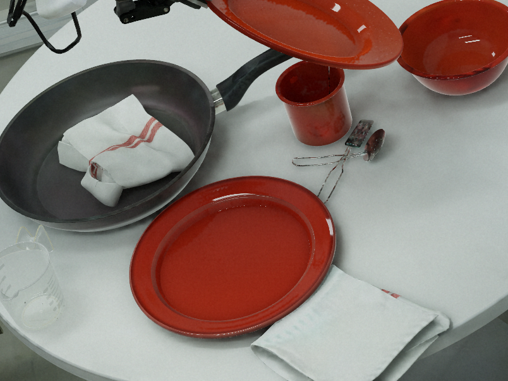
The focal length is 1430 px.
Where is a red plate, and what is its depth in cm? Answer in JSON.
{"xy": [251, 6], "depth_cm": 170.9}
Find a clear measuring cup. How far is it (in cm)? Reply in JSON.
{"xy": [32, 285], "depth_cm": 170.3}
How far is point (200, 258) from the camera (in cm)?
177.1
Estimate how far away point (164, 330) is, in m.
1.708
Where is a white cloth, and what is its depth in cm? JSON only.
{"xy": [341, 318], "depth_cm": 162.0}
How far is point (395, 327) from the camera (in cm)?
158.6
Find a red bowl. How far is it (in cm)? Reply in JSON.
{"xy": [453, 31], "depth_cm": 193.6}
